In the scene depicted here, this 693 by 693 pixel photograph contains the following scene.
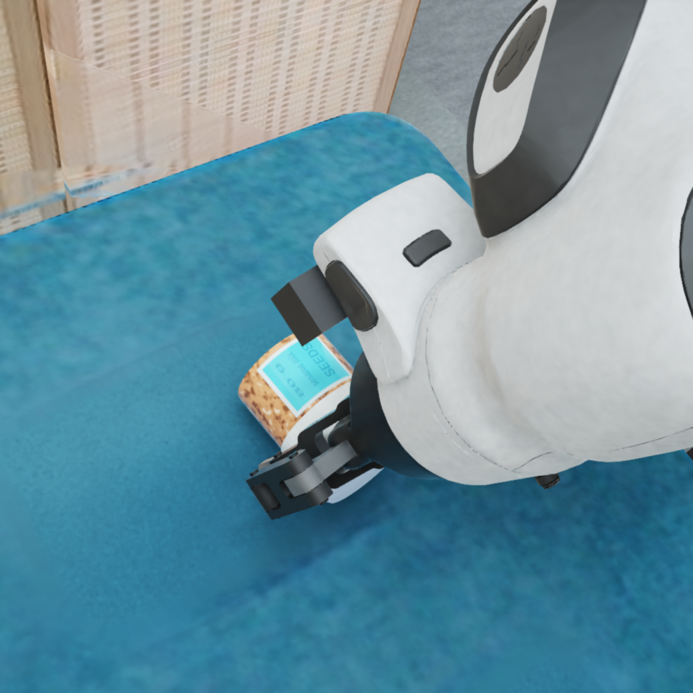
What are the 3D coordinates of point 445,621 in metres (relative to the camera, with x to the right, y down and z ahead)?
(0.056, 0.157, 0.527)

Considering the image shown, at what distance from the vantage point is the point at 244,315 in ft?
1.98

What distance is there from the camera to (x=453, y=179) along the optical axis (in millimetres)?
693

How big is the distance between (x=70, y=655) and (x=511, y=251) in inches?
13.05

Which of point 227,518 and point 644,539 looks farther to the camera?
point 644,539

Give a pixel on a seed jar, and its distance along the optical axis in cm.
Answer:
(306,376), 51.7 cm

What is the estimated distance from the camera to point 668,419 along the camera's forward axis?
258 millimetres

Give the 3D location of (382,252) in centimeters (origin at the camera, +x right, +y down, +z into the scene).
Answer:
(1.4, -3.7, 36.5)

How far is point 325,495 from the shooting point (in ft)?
1.39

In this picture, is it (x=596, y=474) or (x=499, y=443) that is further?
(x=596, y=474)

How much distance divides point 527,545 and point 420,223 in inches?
10.30

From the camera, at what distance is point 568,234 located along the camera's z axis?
10.70 inches

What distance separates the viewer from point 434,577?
1.766ft

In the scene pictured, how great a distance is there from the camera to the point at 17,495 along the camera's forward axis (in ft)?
1.71

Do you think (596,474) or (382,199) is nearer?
(382,199)

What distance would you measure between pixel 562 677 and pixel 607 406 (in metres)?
0.31

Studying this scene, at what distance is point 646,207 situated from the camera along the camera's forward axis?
245mm

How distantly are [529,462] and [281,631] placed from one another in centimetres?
23.2
